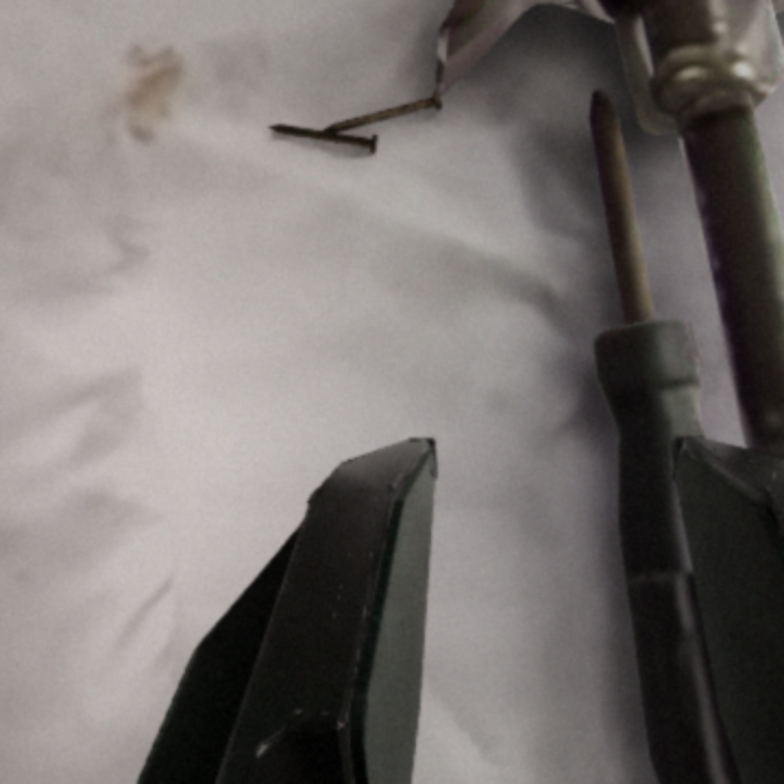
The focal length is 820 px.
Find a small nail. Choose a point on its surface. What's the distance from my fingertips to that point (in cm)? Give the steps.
Where the fingertips would meet: pixel (553, 454), depth ~ 10.4 cm
Small nail: pixel (386, 114), depth ~ 17.1 cm
Ahead = object depth - fingertip depth = 17.1 - 10.4 = 6.7 cm
Right of the fingertips ~ -2.7 cm
Down from the fingertips ~ -6.2 cm
Distance = sqrt(ahead**2 + right**2 + down**2) = sqrt(6.7**2 + (-2.7)**2 + (-6.2)**2) = 9.5 cm
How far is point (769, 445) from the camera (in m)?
0.144
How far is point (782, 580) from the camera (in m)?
0.065
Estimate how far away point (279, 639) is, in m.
0.058
